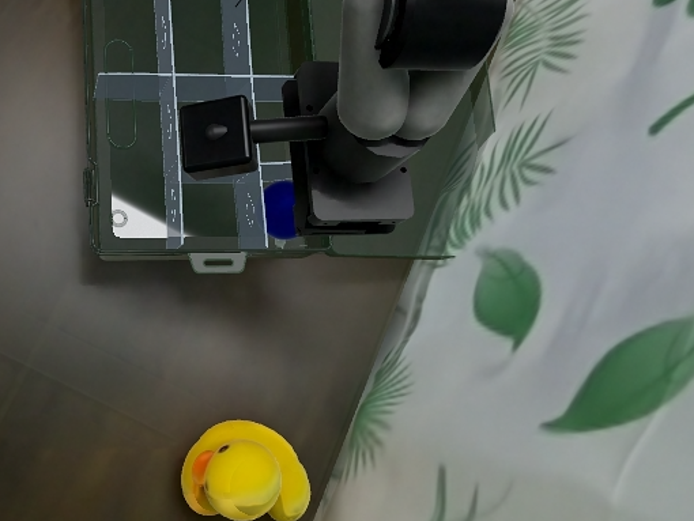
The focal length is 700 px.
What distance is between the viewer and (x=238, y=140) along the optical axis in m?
0.392

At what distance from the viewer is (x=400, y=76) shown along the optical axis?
1.197ft

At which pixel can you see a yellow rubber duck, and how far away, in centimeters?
[230,469], 47.2 centimeters

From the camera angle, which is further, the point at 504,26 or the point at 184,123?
the point at 184,123

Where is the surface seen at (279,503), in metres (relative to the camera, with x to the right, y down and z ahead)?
(-0.052, 0.182, 0.513)

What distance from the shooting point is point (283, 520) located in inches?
20.35

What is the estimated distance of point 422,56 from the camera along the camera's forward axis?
0.344 meters

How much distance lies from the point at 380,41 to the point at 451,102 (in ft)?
0.196

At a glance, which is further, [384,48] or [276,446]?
[276,446]

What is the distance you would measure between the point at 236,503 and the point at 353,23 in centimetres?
31.8

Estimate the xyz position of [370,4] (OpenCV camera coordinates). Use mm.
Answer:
(8, -118, 334)

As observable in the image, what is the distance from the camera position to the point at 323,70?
441 mm

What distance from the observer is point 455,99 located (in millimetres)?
383

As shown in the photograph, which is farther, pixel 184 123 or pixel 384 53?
pixel 184 123

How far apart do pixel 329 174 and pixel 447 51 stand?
0.363ft

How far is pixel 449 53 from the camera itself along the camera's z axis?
34.7 centimetres

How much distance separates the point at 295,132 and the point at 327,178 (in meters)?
0.038

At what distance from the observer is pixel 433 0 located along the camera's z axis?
327 millimetres
